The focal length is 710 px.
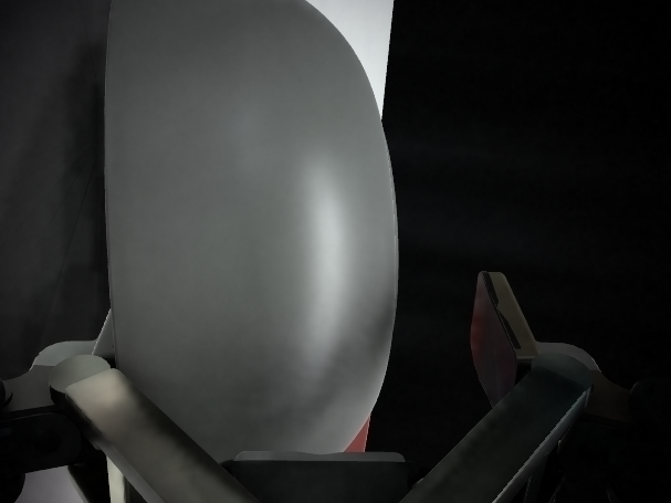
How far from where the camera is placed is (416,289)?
3.390 ft

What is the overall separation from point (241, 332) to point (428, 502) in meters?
0.054

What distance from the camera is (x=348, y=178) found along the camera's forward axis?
0.160m

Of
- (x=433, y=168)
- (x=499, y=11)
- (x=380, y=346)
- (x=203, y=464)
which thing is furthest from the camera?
(x=433, y=168)

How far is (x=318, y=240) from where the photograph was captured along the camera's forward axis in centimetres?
15.2

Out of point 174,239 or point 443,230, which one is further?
point 443,230

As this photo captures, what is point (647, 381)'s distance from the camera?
143 millimetres

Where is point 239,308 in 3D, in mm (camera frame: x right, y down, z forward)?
(-20, 12, 144)

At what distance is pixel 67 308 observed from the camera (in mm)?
231

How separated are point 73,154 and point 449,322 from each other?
2.836 feet

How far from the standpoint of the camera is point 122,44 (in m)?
0.146

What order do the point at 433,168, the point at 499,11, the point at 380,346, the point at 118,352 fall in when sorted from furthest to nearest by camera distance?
the point at 433,168
the point at 499,11
the point at 380,346
the point at 118,352

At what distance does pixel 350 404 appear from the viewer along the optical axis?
17.4 cm

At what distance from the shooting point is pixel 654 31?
92.9cm

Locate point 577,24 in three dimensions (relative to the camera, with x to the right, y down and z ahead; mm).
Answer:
(318, -298, 945)

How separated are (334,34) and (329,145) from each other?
0.139 ft

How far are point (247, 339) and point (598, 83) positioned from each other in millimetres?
916

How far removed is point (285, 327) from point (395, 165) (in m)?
0.896

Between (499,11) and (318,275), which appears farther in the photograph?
(499,11)

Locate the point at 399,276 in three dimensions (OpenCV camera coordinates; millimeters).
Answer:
(92, 37, 1026)

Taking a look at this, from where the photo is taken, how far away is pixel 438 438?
1032 mm

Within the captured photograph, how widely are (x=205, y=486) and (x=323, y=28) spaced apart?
0.119 meters

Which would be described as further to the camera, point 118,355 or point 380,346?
point 380,346
